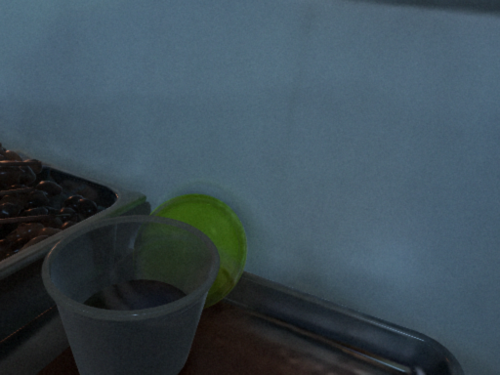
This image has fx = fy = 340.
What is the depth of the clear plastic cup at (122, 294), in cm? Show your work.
Real span ~ 10.4 cm
Edge pixels: (50, 294), (206, 294)
Span in the image = 206 - 50 = 156 px
Depth = focal length * real span / span in the image = 340 * 10.4 / 156 = 22.7 cm
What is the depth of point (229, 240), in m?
0.382
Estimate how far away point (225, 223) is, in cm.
39.1
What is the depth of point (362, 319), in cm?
34.6
